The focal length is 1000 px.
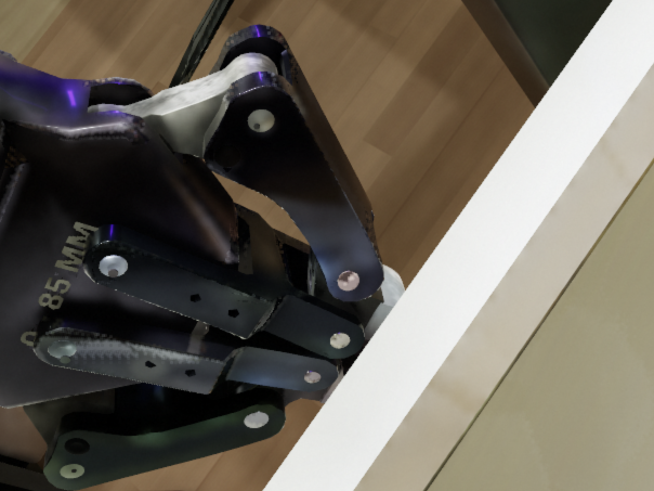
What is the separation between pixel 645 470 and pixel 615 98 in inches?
3.97

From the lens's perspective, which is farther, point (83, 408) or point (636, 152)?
point (83, 408)

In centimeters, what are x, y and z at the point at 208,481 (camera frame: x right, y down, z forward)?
(-15.0, 30.4, 133.1)

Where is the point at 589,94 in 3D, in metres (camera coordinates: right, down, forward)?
(0.057, -0.033, 0.213)

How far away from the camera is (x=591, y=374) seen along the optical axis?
142 millimetres

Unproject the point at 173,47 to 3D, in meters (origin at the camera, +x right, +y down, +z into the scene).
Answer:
(-0.254, -0.335, 1.738)

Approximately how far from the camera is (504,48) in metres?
0.64

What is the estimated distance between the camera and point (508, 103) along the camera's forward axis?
4.329ft

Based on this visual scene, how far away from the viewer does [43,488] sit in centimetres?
138.4

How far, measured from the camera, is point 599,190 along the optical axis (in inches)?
8.51

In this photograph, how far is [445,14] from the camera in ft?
4.74

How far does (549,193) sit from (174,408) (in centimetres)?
11.0

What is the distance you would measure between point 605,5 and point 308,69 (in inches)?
38.11

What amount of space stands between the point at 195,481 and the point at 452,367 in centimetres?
118.3

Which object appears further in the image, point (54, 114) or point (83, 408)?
point (83, 408)

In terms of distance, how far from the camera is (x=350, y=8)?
1553 millimetres

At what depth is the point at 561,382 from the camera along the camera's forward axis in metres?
0.14

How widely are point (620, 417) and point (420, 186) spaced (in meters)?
1.21

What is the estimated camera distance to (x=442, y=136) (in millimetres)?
1357
